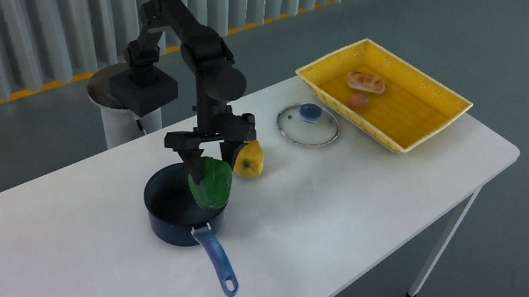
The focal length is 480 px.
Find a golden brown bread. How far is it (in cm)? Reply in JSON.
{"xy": [366, 80], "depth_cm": 142.0}
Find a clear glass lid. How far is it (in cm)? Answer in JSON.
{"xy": [324, 128], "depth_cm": 129.1}
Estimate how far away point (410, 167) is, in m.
1.249
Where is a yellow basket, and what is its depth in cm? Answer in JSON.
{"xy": [398, 117], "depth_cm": 137.6}
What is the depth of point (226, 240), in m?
1.026
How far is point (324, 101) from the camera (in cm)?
139.9
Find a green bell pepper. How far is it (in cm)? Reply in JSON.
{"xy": [208, 189], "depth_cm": 89.6}
